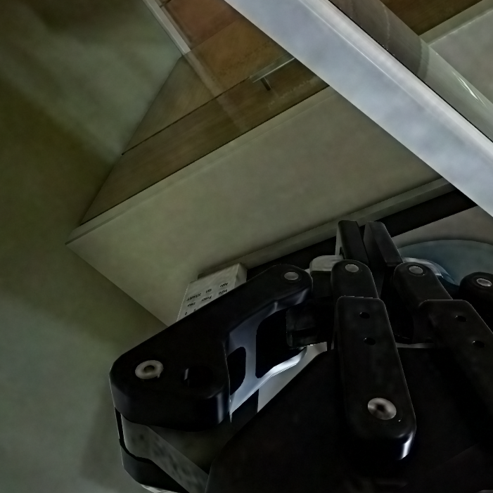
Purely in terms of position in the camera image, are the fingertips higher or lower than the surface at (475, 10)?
lower
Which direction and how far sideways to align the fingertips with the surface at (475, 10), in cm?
right by 17 cm
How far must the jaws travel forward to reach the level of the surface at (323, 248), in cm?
38 cm
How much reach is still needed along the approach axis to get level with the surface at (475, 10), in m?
0.35 m
